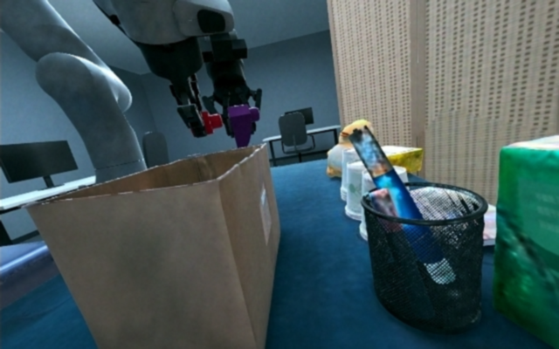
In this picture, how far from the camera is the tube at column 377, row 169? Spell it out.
Two hundred two millimetres.

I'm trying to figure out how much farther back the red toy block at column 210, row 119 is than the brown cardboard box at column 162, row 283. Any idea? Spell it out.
Two hundred fifty-two millimetres.

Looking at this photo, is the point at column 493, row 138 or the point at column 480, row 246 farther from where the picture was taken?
The point at column 493, row 138.

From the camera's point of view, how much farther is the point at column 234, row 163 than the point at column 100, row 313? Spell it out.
Two hundred one millimetres.

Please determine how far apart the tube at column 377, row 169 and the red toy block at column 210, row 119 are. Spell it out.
Three hundred nine millimetres.

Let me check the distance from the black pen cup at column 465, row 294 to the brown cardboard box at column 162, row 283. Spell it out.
Two hundred twelve millimetres.

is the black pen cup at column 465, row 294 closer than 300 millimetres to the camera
Yes.

